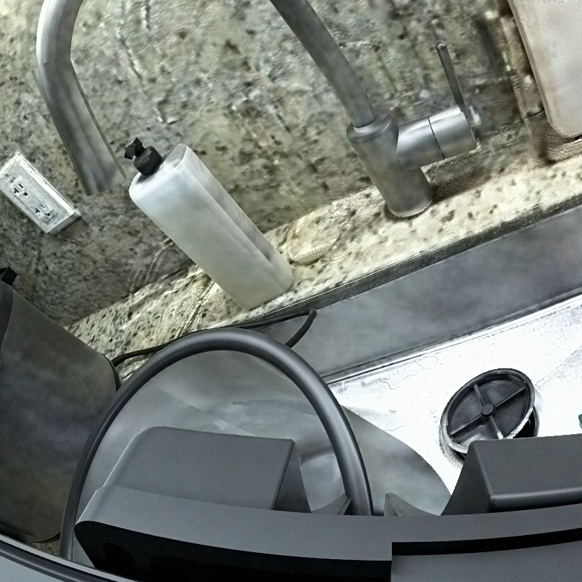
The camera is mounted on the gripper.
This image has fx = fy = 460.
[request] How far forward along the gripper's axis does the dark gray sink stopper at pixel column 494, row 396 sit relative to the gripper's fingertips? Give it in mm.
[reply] 263 mm.
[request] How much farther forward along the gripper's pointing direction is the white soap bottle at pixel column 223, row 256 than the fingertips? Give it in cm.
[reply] 28.0 cm.
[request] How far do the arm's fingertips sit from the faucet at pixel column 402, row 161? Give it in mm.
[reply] 315 mm.
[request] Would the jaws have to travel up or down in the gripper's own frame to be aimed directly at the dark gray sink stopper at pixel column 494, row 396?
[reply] Down.
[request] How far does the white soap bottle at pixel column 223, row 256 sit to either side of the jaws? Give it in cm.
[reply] Left: 13.6 cm.
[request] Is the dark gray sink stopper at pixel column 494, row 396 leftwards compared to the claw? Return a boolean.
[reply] False
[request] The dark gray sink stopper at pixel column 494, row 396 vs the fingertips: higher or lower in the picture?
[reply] Higher.
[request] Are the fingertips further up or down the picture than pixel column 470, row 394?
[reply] Down.
